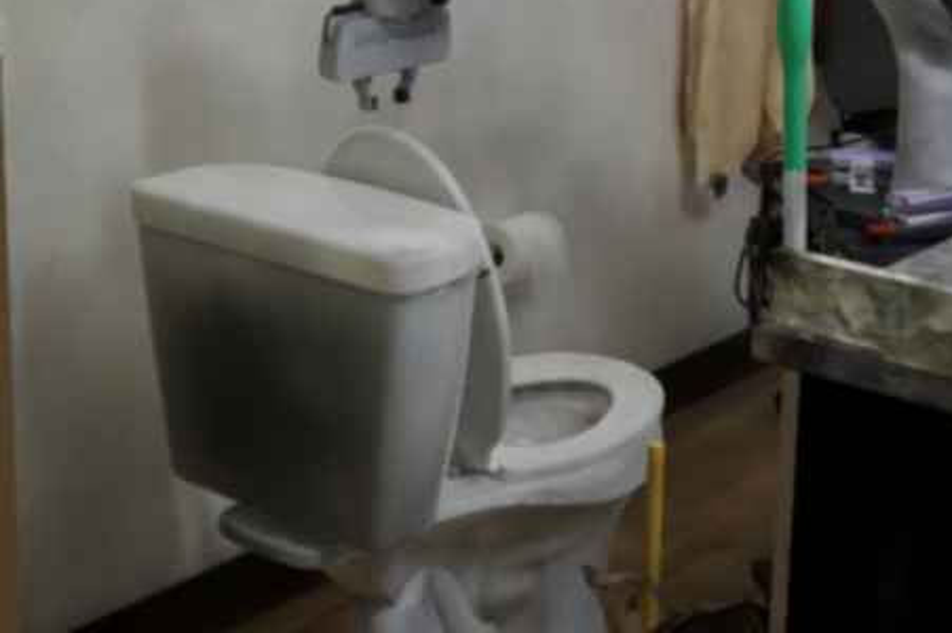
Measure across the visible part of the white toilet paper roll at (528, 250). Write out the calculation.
Physical size ≈ 11.8 cm
Edge pixels: (517, 215), (538, 280)
Size in the image = √((538 - 517)² + (280 - 215)²) = 68 px
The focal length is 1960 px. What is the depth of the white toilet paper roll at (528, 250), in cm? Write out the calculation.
Depth = focal length × physical size / size in the image = 1960 × 11.8 / 68 = 340.1 cm
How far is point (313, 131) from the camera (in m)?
3.014
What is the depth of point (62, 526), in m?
2.744
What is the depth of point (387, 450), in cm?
225.3
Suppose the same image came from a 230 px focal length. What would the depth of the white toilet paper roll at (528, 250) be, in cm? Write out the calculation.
Depth = focal length × physical size / size in the image = 230 × 11.8 / 68 = 39.9 cm
